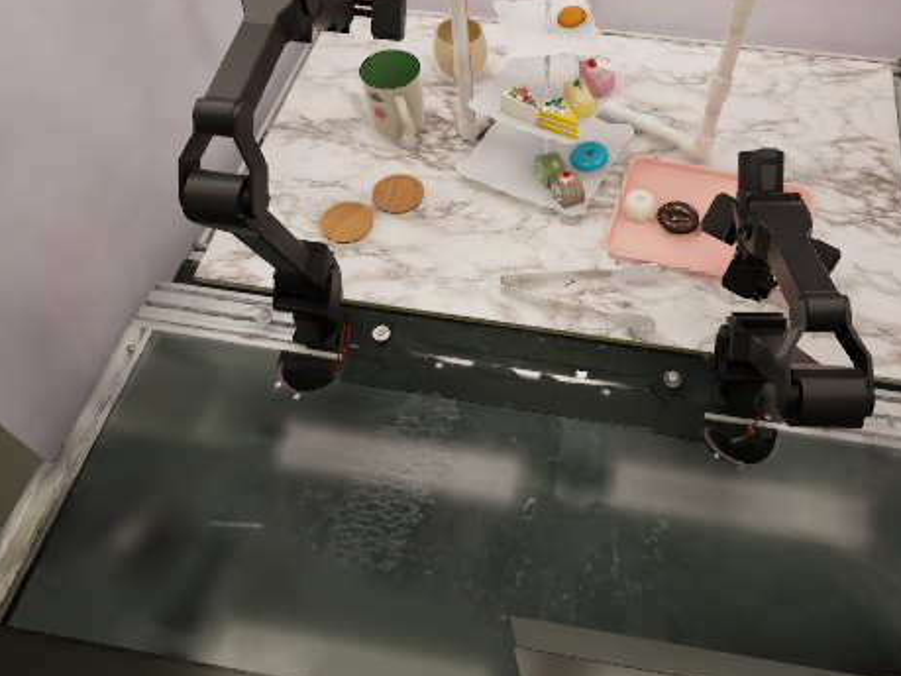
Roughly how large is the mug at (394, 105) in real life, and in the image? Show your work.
Actual size ≈ 15.0 cm
Edge pixels: (387, 49), (399, 137)
Size in the image = √((399 − 387)² + (137 − 49)²) = 89 px
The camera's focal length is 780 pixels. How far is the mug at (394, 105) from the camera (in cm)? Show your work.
Depth = focal length × actual size / size in the image = 780 × 15.0 / 89 = 131.5 cm
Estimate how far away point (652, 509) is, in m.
1.01
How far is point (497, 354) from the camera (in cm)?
113.9
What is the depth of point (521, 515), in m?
1.01
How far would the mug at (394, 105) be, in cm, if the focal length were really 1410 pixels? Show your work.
Depth = focal length × actual size / size in the image = 1410 × 15.0 / 89 = 237.6 cm
